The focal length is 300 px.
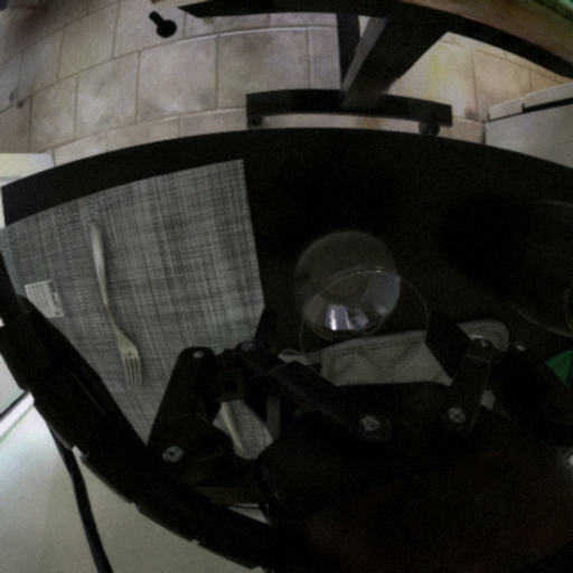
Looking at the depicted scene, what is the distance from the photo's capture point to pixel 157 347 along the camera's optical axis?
0.917ft

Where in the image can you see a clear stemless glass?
(355, 321)

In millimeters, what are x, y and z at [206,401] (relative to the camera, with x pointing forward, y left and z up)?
(107, 31, -44)

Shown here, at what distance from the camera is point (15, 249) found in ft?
0.818

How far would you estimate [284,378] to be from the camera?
0.284 ft

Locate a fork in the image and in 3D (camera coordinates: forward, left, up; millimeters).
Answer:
(127,350), at (279, 168, -68)

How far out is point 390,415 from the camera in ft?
0.256

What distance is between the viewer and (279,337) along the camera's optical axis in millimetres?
269

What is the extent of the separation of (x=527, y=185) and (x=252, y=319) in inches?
11.65

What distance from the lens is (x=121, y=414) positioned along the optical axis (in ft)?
0.159

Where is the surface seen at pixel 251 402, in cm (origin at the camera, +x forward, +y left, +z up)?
(11.2, 1.4, -4.6)

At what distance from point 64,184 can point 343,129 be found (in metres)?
0.268

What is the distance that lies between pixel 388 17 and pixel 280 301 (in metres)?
0.354

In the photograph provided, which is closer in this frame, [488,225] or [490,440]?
[490,440]

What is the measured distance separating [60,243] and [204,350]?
0.838 feet

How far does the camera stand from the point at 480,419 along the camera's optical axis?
7.1cm

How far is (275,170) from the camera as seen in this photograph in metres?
0.222

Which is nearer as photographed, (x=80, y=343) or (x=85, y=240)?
(x=85, y=240)

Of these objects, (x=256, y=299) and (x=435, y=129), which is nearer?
(x=256, y=299)
